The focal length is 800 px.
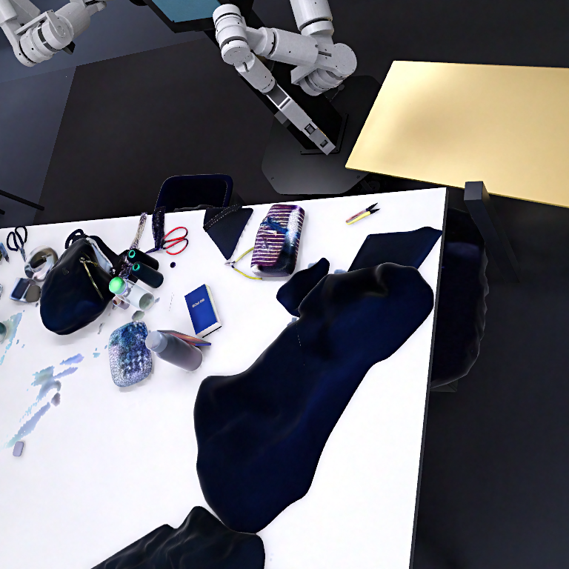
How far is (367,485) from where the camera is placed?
2025mm

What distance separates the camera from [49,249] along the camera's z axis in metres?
2.878

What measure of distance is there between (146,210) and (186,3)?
5.214ft

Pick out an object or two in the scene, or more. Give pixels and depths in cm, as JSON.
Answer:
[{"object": "dark fabric", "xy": [217, 228], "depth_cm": 256.3}, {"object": "dark curved strip", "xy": [158, 238], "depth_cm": 267.1}, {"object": "purple striped pouch", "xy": [284, 240], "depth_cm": 234.3}, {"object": "gray water flask", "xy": [192, 354], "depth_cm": 236.3}, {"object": "black handbag", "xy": [70, 307], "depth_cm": 258.0}, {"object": "large black garment", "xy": [251, 434], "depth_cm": 218.3}]

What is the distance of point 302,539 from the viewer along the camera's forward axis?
205.5cm

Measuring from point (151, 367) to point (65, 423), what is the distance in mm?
367

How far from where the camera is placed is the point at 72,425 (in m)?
2.564

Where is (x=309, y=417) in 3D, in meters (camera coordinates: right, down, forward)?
(0.066, 0.354, 2.131)

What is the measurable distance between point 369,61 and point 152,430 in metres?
1.962

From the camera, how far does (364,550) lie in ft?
6.457

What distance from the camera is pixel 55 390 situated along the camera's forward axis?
8.711ft

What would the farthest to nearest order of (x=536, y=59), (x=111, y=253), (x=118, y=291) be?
(x=536, y=59), (x=111, y=253), (x=118, y=291)

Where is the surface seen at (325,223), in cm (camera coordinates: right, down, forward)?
(12.2, -18.2, 237.9)

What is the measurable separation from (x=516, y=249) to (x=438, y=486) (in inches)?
34.87

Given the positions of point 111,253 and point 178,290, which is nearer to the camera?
point 178,290

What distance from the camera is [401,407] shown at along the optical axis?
205.7 centimetres

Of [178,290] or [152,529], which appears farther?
[178,290]

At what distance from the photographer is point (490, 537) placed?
2570 millimetres
